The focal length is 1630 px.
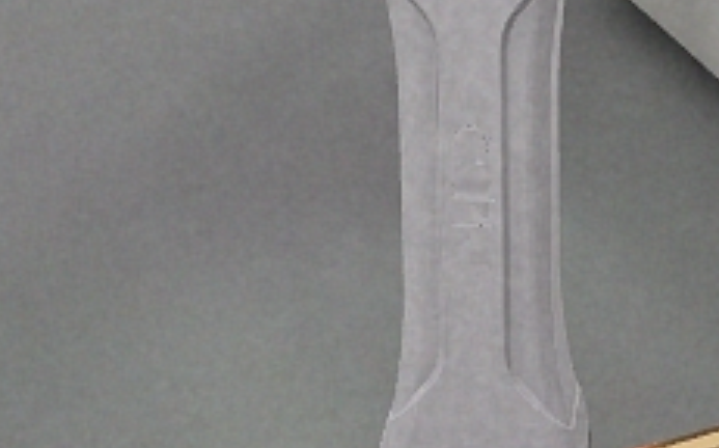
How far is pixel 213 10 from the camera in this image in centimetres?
93.8

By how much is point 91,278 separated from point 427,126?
352 mm

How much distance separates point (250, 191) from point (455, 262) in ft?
1.12

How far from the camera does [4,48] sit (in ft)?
3.09

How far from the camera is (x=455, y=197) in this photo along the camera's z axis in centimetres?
50.6

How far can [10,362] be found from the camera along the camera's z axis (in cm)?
78.6

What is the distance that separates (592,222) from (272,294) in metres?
0.16

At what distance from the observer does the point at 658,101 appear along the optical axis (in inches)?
33.18

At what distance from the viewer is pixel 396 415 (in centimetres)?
53.2

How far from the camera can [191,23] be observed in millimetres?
933

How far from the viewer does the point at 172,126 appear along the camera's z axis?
0.88 m

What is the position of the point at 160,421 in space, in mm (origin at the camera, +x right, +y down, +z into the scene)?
(-92, 91, 751)

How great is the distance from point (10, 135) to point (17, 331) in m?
0.14

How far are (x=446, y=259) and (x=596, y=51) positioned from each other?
1.275 feet

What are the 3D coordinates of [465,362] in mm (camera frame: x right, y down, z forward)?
(33, 44, 519)

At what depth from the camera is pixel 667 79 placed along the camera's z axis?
2.795 ft

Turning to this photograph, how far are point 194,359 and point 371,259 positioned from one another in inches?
3.91

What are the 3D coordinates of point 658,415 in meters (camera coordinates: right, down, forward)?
(0.130, 0.083, 0.719)
